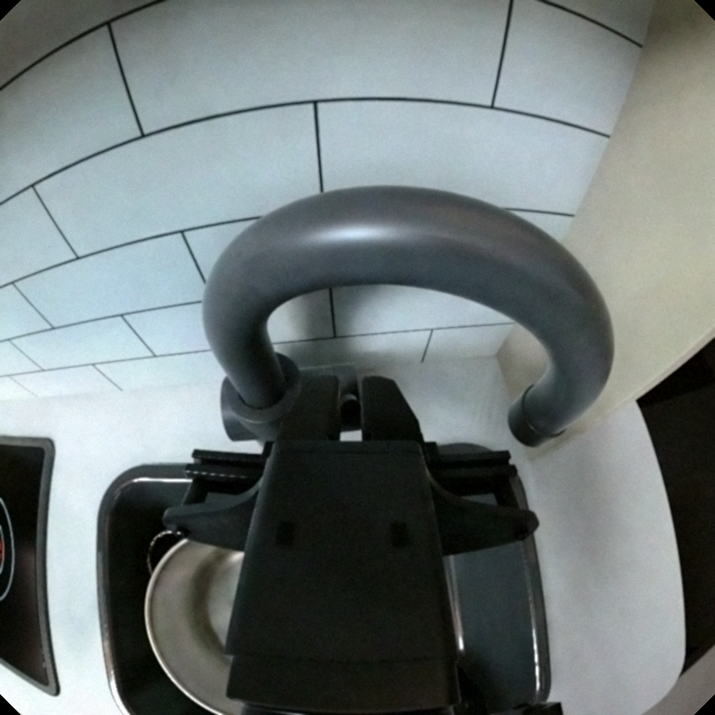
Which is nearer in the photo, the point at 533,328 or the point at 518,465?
the point at 533,328

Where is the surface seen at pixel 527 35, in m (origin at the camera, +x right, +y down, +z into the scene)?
(0.044, -0.083, 0.051)

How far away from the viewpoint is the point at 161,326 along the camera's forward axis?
140mm

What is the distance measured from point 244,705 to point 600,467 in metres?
0.207

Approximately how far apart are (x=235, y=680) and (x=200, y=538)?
0.062 m

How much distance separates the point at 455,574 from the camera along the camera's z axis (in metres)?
0.181

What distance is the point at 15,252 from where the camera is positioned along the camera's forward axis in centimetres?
8.3

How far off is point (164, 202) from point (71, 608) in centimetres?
23.2

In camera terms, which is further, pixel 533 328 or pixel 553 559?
pixel 553 559

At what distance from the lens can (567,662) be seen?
0.335 feet

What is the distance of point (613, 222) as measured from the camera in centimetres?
8.6

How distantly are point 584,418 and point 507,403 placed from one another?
0.067 m

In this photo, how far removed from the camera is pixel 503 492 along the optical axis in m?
0.084

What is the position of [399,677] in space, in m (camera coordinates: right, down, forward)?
(0.005, 0.034, 0.024)

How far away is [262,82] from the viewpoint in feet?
0.205

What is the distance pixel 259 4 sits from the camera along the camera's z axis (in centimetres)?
4.4
